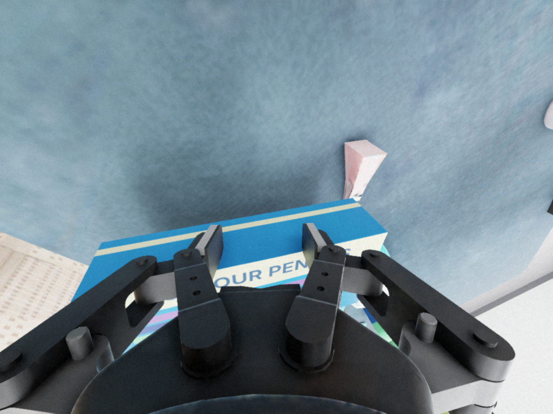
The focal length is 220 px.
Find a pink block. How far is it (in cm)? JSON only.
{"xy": [359, 165], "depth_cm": 21.7}
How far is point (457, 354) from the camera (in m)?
0.061
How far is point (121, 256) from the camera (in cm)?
14.9
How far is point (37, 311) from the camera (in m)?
0.603
